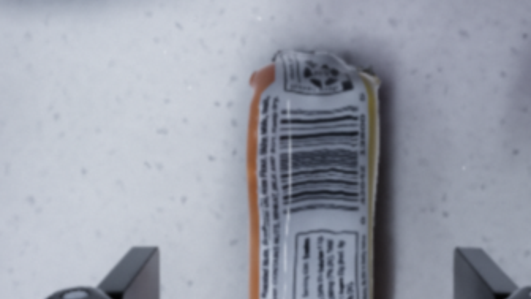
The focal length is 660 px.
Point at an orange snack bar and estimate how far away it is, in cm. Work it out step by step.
Position in the image: (294, 162)
Edges: (248, 195), (374, 198)
Size in the image = √((374 − 248)² + (198 − 195)²) = 126 px
Real size ≈ 4.0 cm
Distance = focal length × real size / size in the image = 660 × 4.0 / 126 = 21.0 cm
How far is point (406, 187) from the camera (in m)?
0.234
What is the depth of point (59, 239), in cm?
23.6
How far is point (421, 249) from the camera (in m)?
0.235
